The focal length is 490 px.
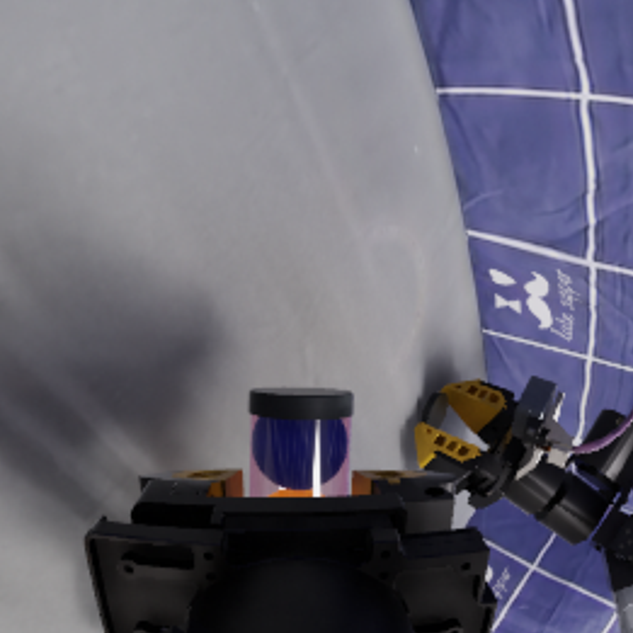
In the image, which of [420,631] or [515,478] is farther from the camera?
[515,478]

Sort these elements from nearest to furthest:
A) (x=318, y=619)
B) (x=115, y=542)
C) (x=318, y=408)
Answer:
(x=318, y=619) < (x=115, y=542) < (x=318, y=408)

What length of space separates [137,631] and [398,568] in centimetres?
6.8

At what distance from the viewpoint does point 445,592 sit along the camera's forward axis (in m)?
0.110

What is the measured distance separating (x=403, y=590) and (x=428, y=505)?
27mm

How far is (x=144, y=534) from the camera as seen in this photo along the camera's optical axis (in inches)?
4.04

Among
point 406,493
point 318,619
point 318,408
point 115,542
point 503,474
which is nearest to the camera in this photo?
point 318,619

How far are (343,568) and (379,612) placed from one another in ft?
0.047

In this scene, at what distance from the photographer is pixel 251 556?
106 mm

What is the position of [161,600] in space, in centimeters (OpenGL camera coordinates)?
(-3.8, -7.3, -10.7)

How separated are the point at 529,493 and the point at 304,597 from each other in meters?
0.381

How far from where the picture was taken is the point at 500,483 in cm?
38.9

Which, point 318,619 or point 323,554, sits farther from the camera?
point 323,554

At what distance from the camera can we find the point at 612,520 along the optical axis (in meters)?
0.353

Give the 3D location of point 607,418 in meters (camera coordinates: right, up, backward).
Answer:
(0.280, -0.102, -0.414)

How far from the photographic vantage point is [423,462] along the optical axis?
42.9 cm

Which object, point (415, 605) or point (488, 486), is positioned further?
point (488, 486)

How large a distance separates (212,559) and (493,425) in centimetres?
40.4

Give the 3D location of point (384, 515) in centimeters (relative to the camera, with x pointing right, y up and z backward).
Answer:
(1.7, -5.0, -11.6)

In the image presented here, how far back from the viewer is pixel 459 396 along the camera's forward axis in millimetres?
459

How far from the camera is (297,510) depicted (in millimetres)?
116

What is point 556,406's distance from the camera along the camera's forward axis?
1.207 ft
